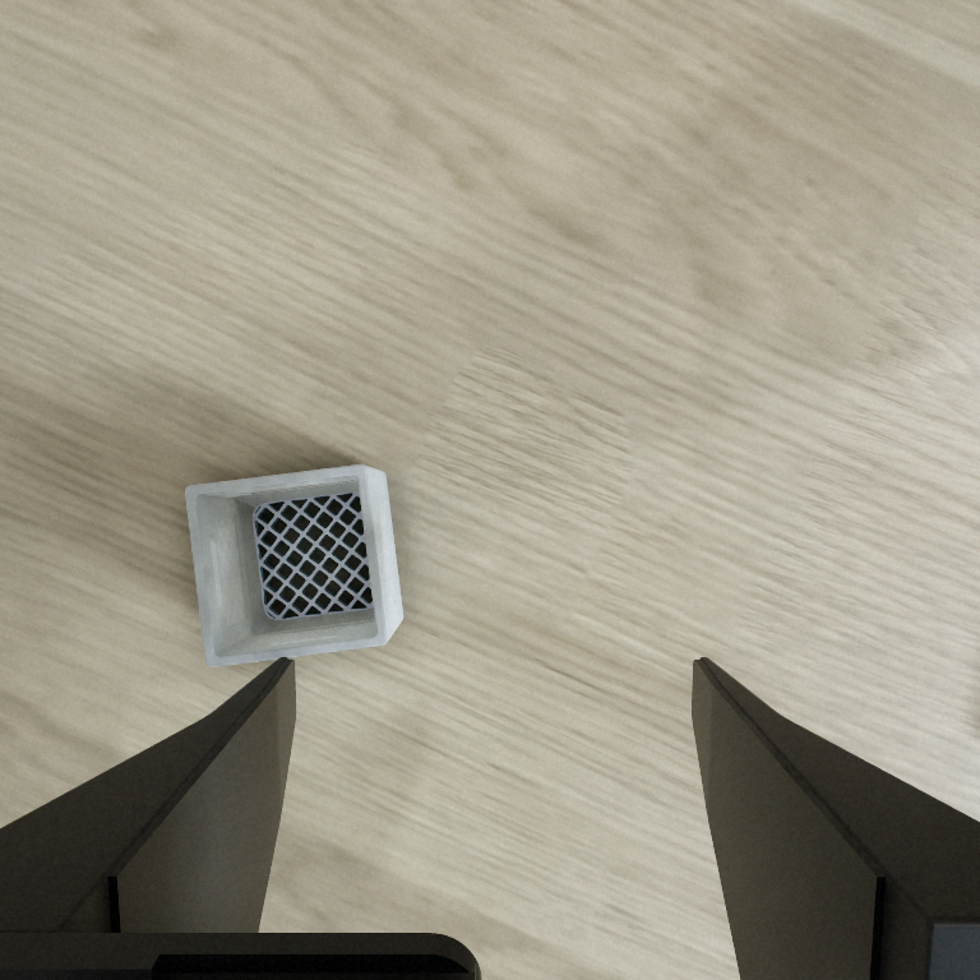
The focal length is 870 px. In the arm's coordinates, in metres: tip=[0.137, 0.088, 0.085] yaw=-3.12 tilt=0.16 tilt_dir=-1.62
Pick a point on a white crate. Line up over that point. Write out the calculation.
White crate: pixel (217, 504)
Where the gripper would land: (490, 638)
Gap right in the picture ≈ -0.063 m
Gap up in the picture ≈ 0.034 m
Picture right, in the arm's axes = (cos(yaw), sin(yaw)) = (cos(-3.12), sin(-3.12)) = (-1.000, -0.022)
Picture up, in the arm's axes = (-sin(yaw), cos(yaw)) = (0.022, -1.000)
Move = gap right × picture right + gap up × picture up = -0.063 × (-1.000, -0.022) + 0.034 × (0.022, -1.000) = (0.064, -0.033) m
Target = tip + move = (0.137, 0.088) + (0.064, -0.033) = (0.201, 0.055) m
Distance to move = √(0.064² + (-0.033)²) = 0.072 m
Lined up already (within 0.02 m)? 0.072 ≥ 0.02, so no
